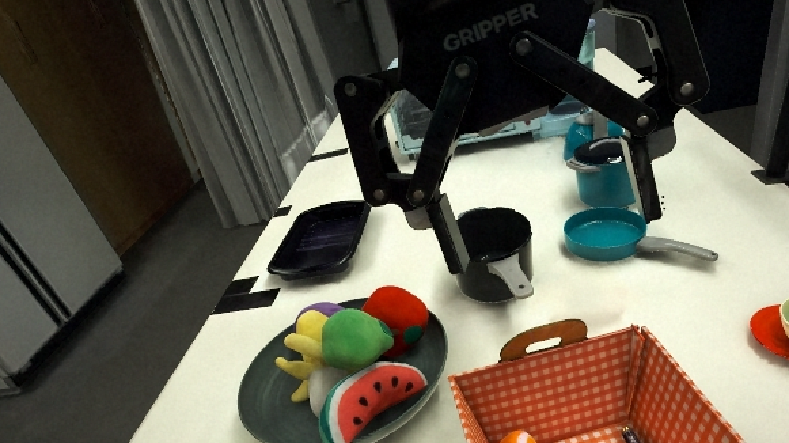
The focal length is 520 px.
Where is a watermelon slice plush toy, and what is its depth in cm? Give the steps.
Position in the image: (395, 382)
Endpoints: (320, 433), (408, 364)
Apparent size = √((408 - 320)² + (433 - 364)²) = 112 px
True size ≈ 12.0 cm
Depth = focal length · true size / apparent size = 520 · 12.0 / 112 = 55.7 cm
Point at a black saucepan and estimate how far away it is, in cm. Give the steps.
Position in the image: (504, 234)
Endpoints: (494, 207), (494, 302)
Apparent size = 302 - 207 = 95 px
True size ≈ 13.6 cm
Depth = focal length · true size / apparent size = 520 · 13.6 / 95 = 74.4 cm
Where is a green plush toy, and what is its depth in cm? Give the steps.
Position in the image: (345, 334)
Endpoints: (323, 326), (379, 355)
Apparent size = √((379 - 323)² + (355 - 326)²) = 63 px
True size ≈ 6.7 cm
Depth = focal length · true size / apparent size = 520 · 6.7 / 63 = 55.3 cm
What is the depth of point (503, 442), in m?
0.439
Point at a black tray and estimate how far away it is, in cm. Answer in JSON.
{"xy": [317, 246], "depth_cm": 93.9}
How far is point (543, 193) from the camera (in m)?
0.928
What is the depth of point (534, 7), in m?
0.202
